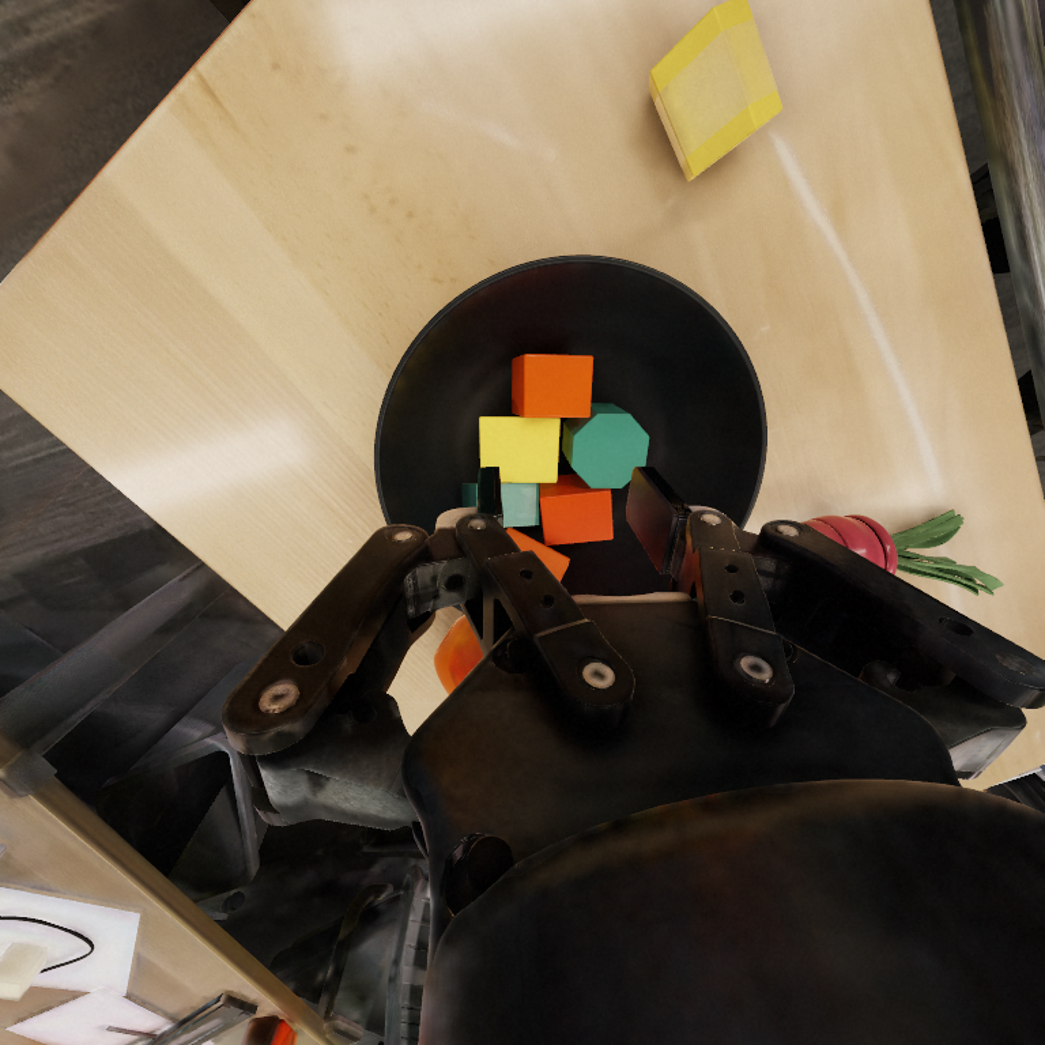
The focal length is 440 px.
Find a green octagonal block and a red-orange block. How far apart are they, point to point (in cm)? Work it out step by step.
Green octagonal block: pixel (615, 456), depth ~ 21.5 cm
Red-orange block: pixel (547, 373), depth ~ 19.9 cm
Offset in the image plane ~ 4.9 cm
Depth offset = 21.5 - 19.9 = 1.6 cm
Distance = sqrt(offset in the image plane**2 + depth offset**2) = sqrt(4.9**2 + 1.6**2) = 5.2 cm
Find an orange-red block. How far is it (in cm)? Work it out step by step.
Position in the image: (568, 502)
Edges: (541, 511), (612, 504)
Span in pixels = sqrt((612 - 541)**2 + (511 - 504)**2) = 71 px
Physical span ~ 3.6 cm
Depth = focal length * physical span / span in pixels = 440 * 3.6 / 71 = 22.3 cm
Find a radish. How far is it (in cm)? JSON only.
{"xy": [943, 568], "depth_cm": 26.5}
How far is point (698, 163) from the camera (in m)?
0.182
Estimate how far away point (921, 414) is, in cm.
25.6
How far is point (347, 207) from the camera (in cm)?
20.5
